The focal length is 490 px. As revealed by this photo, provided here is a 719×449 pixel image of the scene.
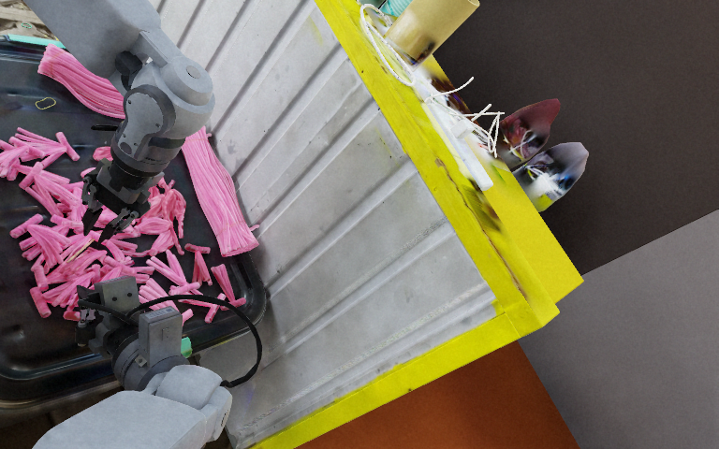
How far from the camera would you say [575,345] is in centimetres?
208.1

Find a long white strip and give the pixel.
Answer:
(452, 129)

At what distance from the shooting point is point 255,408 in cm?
109.1

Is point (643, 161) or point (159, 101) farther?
point (643, 161)

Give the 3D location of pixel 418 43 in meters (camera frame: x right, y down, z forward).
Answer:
(0.100, -0.306, 0.821)

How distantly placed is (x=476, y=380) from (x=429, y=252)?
4.341 feet

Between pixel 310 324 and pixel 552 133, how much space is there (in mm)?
761

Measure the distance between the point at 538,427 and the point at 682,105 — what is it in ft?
4.79

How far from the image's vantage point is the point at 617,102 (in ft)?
3.65

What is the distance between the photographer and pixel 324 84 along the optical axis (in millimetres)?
847

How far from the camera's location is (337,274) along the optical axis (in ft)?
2.89

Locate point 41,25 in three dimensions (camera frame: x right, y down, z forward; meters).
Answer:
(-0.979, -0.613, 1.497)

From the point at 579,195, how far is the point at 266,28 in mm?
821

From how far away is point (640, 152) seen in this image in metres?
1.10

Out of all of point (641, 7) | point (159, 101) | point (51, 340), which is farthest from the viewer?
point (641, 7)

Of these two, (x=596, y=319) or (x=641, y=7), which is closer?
(x=641, y=7)

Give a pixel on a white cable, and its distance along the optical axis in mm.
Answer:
(364, 22), 797 mm

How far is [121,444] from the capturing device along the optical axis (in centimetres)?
38.5

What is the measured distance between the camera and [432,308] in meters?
0.76
